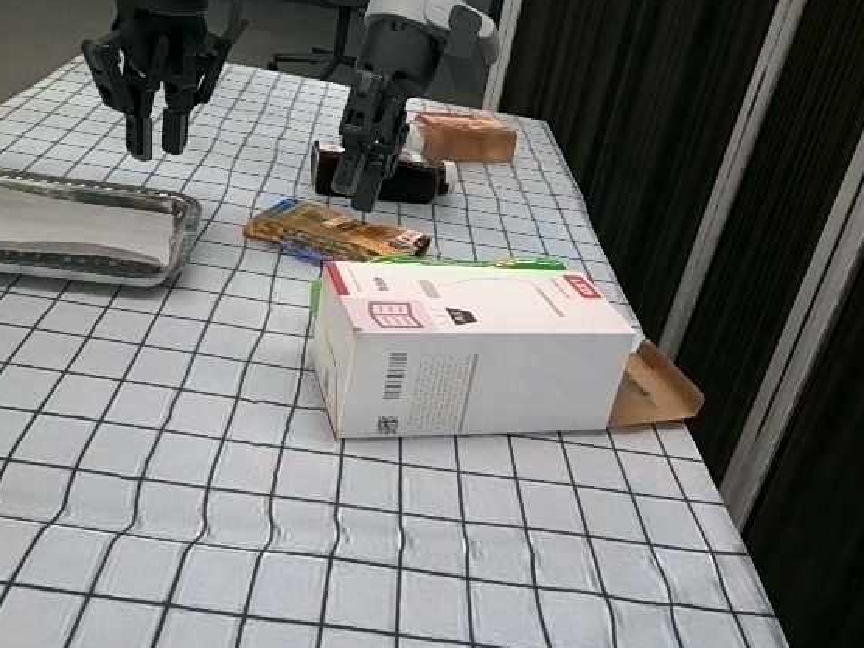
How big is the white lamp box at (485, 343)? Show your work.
Real span ≈ 22.1 cm
Endpoints: (312, 351), (633, 338)
Span in pixels = √((633 - 312)² + (351 - 338)²) = 321 px
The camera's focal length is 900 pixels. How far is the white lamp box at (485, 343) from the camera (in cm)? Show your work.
Distance = focal length × real span / span in pixels = 900 × 22.1 / 321 = 62.0 cm
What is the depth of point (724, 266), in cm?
140.4
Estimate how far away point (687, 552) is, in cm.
54.1
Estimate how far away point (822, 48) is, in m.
1.179
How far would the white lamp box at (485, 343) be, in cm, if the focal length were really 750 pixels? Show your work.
Distance = focal length × real span / span in pixels = 750 × 22.1 / 321 = 51.6 cm
